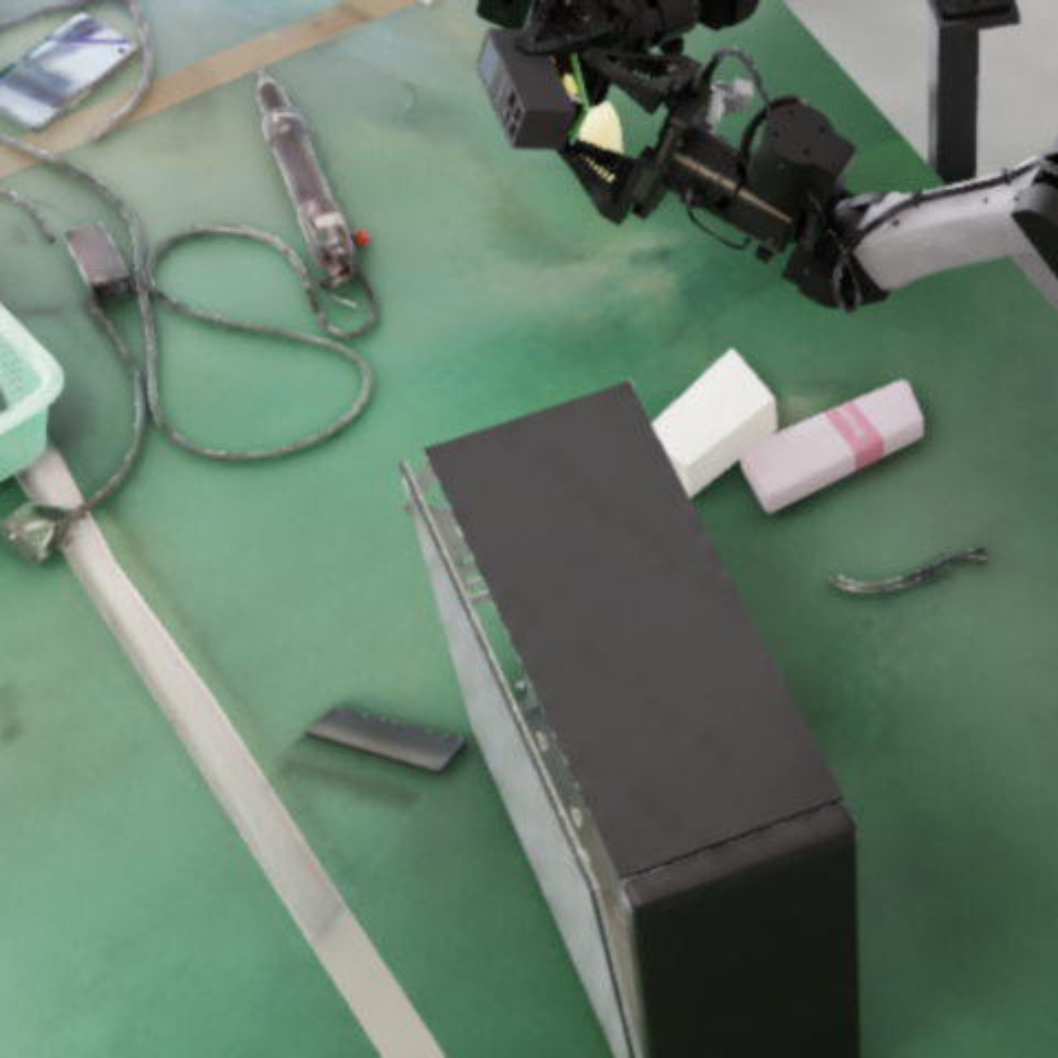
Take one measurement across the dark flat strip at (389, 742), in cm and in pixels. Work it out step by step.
Real size ≈ 12.0 cm
Endpoints: (315, 724), (455, 759)
Size in pixels = sqrt((455 - 315)^2 + (759 - 724)^2) = 144 px
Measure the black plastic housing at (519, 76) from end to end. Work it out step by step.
Real size ≈ 11.0 cm
Endpoints: (498, 28), (553, 149)
Size in pixels = sqrt((553 - 498)^2 + (149 - 28)^2) = 133 px
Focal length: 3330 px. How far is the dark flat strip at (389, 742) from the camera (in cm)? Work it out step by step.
Distance = focal length * real size / size in pixels = 3330 * 12.0 / 144 = 277.5 cm
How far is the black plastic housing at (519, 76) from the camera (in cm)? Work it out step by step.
Distance = focal length * real size / size in pixels = 3330 * 11.0 / 133 = 275.4 cm
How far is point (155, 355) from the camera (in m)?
2.94
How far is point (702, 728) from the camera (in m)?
2.25
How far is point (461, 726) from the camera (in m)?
2.69
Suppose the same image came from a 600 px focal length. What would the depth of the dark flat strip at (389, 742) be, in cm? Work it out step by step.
Distance = focal length * real size / size in pixels = 600 * 12.0 / 144 = 50.0 cm
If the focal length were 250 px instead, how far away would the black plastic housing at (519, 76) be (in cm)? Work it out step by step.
Distance = focal length * real size / size in pixels = 250 * 11.0 / 133 = 20.7 cm
